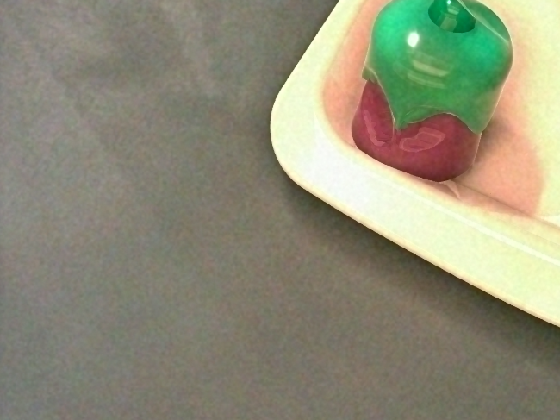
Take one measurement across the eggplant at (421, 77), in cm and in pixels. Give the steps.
Actual span ≈ 2.9 cm
Edges: (366, 56), (496, 107)
Apparent span = √((496 - 366)² + (107 - 56)²) = 140 px
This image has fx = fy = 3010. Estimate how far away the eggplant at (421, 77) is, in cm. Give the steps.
Distance = focal length × actual span / apparent span = 3010 × 2.9 / 140 = 62.4 cm
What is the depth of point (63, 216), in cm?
64.0
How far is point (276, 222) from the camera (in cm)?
63.6
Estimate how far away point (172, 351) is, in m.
0.619
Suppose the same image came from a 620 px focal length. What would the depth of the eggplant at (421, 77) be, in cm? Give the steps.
Distance = focal length × actual span / apparent span = 620 × 2.9 / 140 = 12.8 cm
